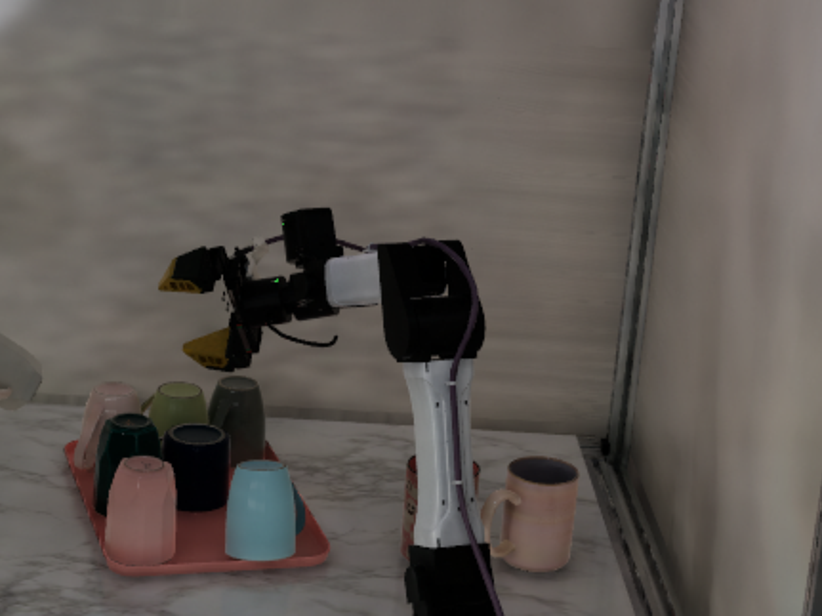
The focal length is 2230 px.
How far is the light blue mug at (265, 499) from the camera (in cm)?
267.2
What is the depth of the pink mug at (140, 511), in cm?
255.8
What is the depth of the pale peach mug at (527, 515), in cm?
269.1
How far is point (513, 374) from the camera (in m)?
3.108
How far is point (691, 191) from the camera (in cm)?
284.6
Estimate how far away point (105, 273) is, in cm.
302.4
